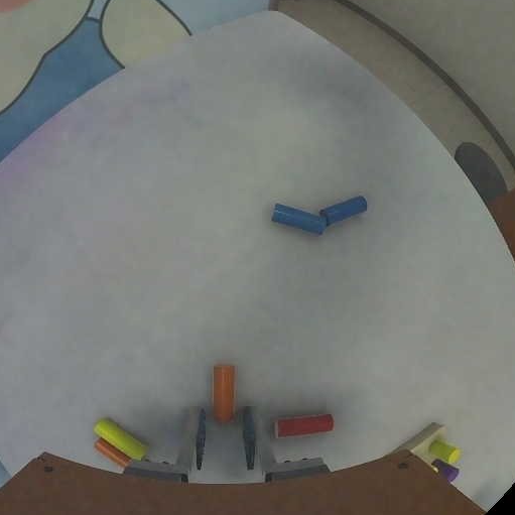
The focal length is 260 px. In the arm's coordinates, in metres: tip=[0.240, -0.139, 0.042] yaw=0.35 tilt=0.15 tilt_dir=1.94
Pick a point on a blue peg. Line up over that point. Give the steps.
Blue peg: at (300, 221)
Going straight down, the gripper lands at: (224, 416)
Gap right in the picture ≈ 0.057 m
Gap up in the picture ≈ 0.141 m
Picture right, in the arm's axes = (cos(yaw), sin(yaw)) = (cos(0.35), sin(0.35)) = (0.939, 0.343)
Picture up, in the arm's axes = (-sin(yaw), cos(yaw)) = (-0.343, 0.939)
Move = gap right × picture right + gap up × picture up = 0.057 × (0.939, 0.343) + 0.141 × (-0.343, 0.939) = (0.005, 0.152) m
Goal = tip + move = (0.240, -0.139) + (0.005, 0.152) = (0.245, 0.013) m
Length of the move = √(0.005² + 0.152²) = 0.152 m
Lined up already (within 0.02 m)? 0.152 ≥ 0.02, so no
